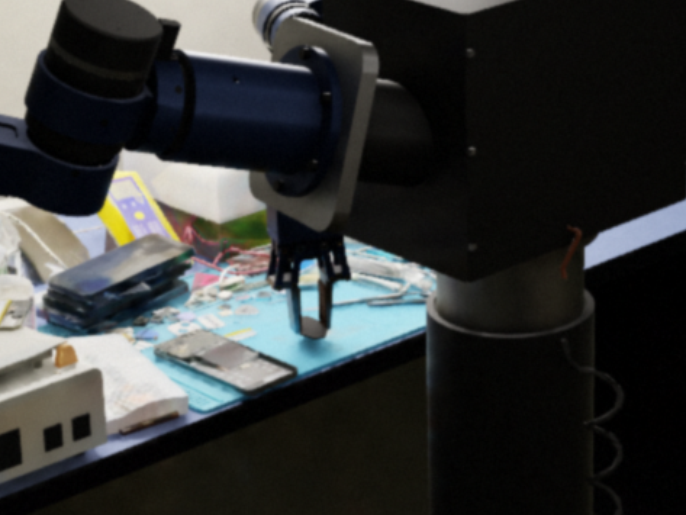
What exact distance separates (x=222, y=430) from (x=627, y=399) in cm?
133.1

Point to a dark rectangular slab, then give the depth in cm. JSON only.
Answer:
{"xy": [60, 305], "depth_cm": 284.4}

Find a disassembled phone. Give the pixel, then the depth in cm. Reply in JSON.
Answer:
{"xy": [242, 363], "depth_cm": 274.8}

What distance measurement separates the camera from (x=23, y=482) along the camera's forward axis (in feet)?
8.245

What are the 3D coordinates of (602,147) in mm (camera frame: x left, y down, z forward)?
(-232, -99, 2211)

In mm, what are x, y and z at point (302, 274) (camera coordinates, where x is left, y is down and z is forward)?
(49, 21, 2963)

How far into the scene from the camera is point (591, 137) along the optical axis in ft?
7.206

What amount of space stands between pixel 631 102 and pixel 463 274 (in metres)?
0.234

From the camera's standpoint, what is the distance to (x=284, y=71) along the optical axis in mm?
2068

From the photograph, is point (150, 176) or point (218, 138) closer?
point (218, 138)

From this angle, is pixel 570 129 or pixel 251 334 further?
pixel 251 334

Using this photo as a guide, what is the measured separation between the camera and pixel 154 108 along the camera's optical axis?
1.998m

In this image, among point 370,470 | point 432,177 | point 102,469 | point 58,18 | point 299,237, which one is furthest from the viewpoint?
point 370,470

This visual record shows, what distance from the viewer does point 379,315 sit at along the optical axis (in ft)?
9.418

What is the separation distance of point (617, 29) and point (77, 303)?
876mm

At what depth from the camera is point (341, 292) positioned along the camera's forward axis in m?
2.938

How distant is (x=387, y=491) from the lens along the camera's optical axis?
3824mm

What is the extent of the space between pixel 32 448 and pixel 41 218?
0.549m

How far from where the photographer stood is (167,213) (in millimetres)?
3094
